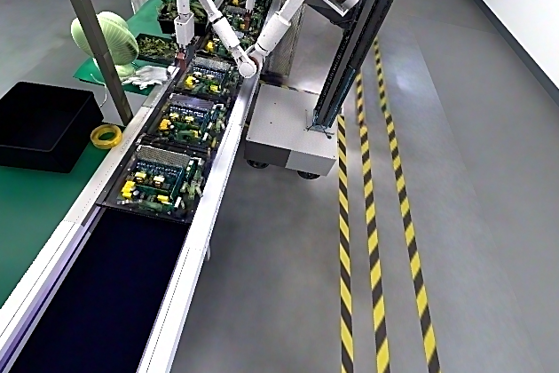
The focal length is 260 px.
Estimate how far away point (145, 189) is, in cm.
87.2
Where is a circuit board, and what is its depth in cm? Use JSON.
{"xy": [172, 180], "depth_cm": 92.7}
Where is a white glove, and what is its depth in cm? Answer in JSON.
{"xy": [151, 77], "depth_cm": 118.1}
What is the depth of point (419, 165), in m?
2.154
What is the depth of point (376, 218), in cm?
180.1
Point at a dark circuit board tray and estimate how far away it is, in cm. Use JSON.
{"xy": [234, 87], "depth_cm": 126.8}
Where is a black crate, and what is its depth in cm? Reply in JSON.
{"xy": [52, 120], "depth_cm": 98.9}
